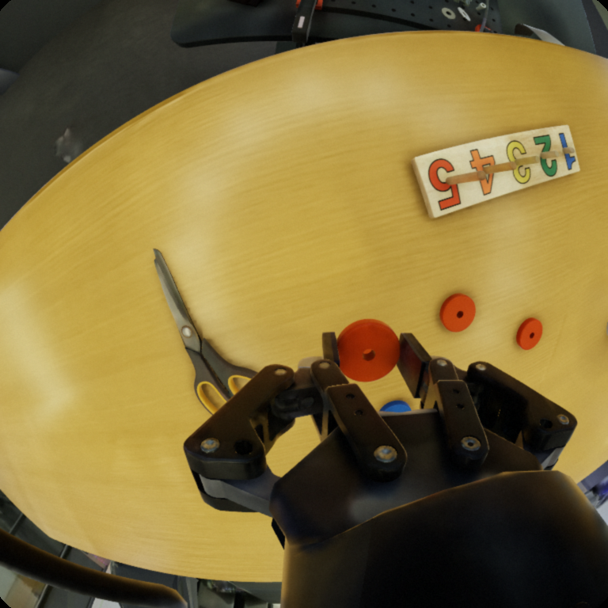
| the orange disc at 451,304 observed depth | 25 centimetres |
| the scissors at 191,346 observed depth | 26 centimetres |
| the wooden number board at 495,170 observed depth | 19 centimetres |
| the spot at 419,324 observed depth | 26 centimetres |
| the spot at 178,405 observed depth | 30 centimetres |
